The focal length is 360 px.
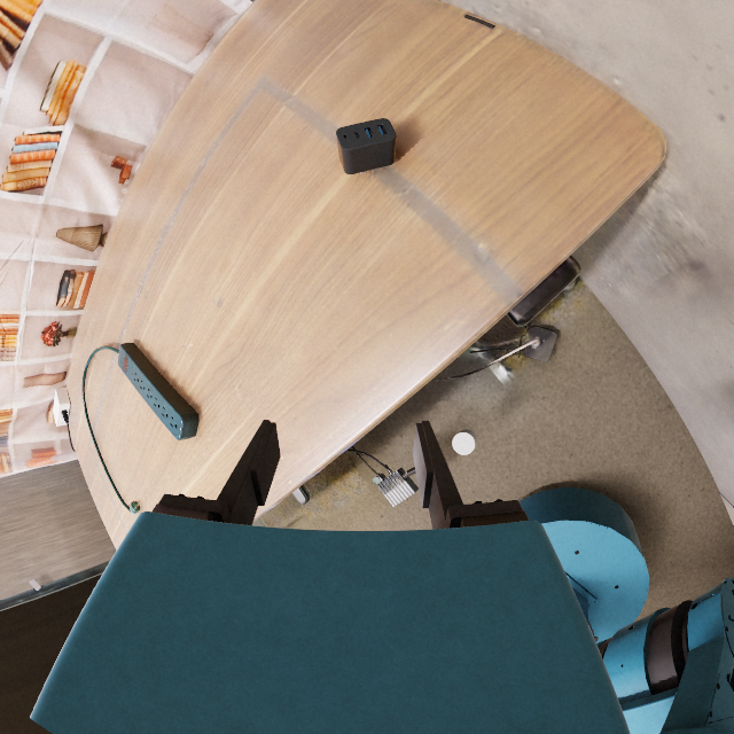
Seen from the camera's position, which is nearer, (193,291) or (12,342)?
(193,291)

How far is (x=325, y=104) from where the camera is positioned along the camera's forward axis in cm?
35.9

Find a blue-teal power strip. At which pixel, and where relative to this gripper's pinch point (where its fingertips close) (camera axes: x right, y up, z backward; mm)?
[155,391], offset (-330, -1, -326)

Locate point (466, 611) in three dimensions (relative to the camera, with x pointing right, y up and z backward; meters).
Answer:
(0.025, -0.061, -0.073)

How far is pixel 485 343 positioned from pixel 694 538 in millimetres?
1067

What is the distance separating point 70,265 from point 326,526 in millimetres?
1418

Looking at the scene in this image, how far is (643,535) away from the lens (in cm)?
88.4

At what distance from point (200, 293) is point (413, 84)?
0.399m

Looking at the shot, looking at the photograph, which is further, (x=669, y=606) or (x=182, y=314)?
(x=669, y=606)

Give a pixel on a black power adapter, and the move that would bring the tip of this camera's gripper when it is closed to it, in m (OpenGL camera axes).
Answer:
[358, 153], offset (0.003, 0.235, -0.104)

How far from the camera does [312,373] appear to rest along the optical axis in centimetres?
39.4

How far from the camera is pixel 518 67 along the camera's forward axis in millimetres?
249

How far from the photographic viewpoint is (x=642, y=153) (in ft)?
0.690

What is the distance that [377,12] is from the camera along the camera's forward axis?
310mm

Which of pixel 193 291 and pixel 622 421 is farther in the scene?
pixel 622 421

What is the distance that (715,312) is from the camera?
1.054ft

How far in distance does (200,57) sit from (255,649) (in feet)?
2.811

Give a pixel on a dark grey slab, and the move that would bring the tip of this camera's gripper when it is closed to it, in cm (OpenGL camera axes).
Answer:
(537, 333), offset (53.2, 14.2, -83.0)

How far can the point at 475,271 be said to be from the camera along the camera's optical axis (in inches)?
11.81

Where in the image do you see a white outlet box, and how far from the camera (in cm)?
[60, 420], 92.4 cm

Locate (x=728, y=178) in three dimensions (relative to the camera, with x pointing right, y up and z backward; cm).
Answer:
(29.5, 15.4, -15.7)
